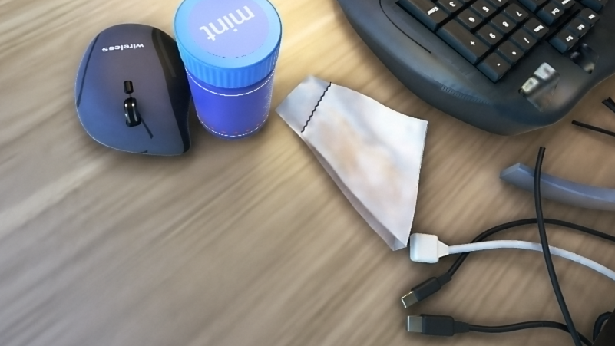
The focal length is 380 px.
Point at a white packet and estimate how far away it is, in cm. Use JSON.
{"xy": [381, 167], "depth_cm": 26.8}
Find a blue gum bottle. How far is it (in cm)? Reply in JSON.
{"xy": [224, 19], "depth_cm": 19.1}
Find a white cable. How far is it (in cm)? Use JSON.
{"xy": [435, 248], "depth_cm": 25.4}
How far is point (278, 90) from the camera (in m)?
0.29
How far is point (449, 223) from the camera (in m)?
0.27
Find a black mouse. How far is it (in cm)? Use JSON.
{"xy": [119, 62], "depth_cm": 23.8}
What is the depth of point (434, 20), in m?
0.29
